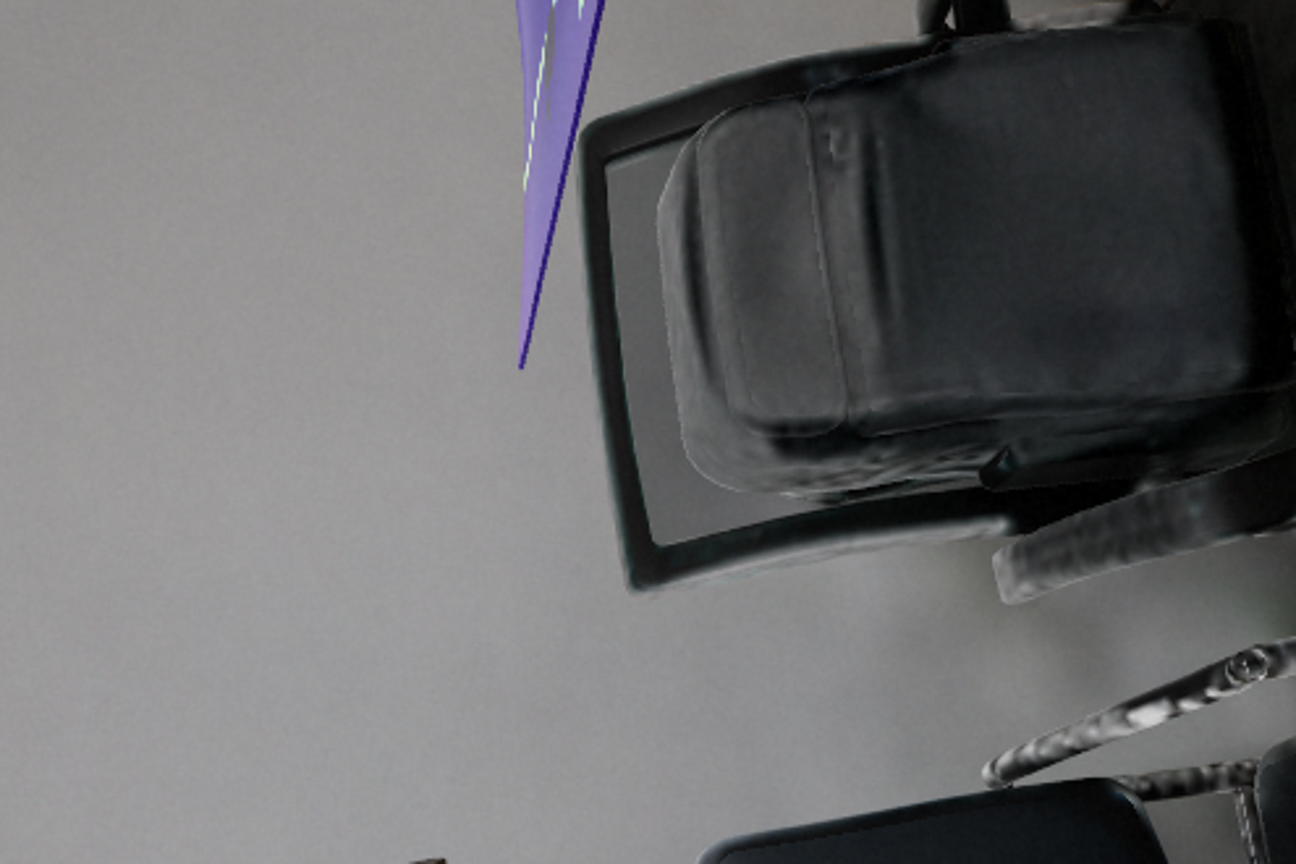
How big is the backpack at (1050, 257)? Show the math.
Actual size ~ 45.2 cm
Endpoints: (665, 306), (1277, 229)
Apparent size = sqrt((1277 - 665)**2 + (306 - 229)**2) = 617 px
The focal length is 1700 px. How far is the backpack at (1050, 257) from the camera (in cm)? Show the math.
Depth = focal length * actual size / apparent size = 1700 * 45.2 / 617 = 124.5 cm
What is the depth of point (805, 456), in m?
1.24
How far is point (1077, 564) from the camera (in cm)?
117.6
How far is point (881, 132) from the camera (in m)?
1.26
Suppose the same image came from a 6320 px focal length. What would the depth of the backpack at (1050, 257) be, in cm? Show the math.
Depth = focal length * actual size / apparent size = 6320 * 45.2 / 617 = 463.0 cm
